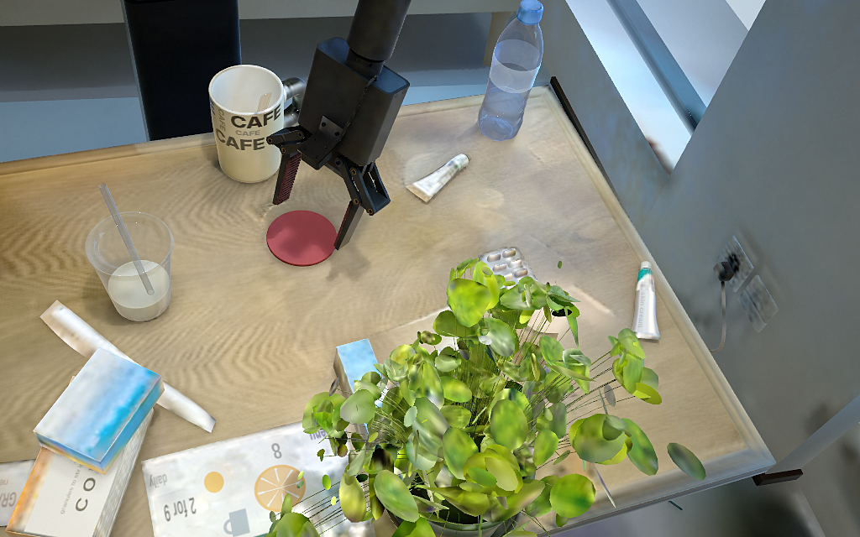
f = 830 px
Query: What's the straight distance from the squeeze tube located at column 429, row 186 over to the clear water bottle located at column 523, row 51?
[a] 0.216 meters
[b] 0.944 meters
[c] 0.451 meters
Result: [a]
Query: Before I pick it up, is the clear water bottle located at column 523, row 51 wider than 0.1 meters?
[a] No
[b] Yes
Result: [a]
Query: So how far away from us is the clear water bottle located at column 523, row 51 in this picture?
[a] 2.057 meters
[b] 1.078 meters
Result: [b]
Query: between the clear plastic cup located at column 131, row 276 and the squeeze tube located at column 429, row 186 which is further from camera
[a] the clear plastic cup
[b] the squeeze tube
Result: [b]
